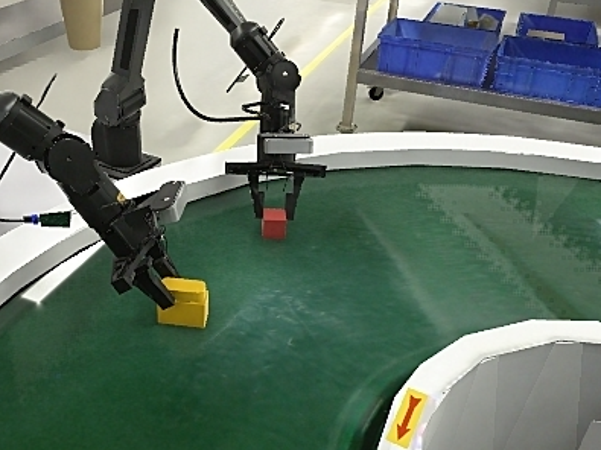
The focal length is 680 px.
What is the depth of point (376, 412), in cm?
78.1
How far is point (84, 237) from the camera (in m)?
1.043
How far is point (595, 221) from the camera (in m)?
1.168
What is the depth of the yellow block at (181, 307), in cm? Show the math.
Real size ~ 6.1 cm
Edges: (180, 325), (185, 279)
Apparent size = sqrt((185 - 180)**2 + (325 - 279)**2) = 46 px
Depth = focal length * real size / apparent size = 680 * 6.1 / 46 = 90.2 cm
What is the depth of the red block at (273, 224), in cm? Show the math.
Real size ~ 4.8 cm
Edges: (273, 208), (273, 238)
Apparent size = 238 - 208 = 30 px
Depth = focal length * real size / apparent size = 680 * 4.8 / 30 = 108.8 cm
